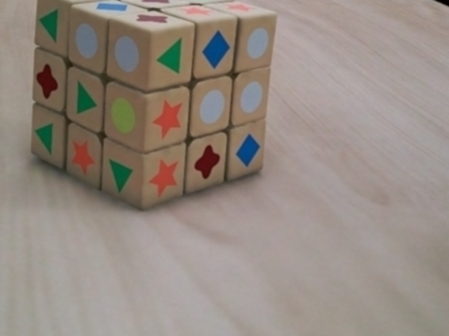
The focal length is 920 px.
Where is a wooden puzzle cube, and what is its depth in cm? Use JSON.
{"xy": [149, 66], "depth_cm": 26.4}
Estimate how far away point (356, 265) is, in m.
0.251
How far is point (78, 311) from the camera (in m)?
0.219
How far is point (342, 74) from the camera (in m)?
0.449
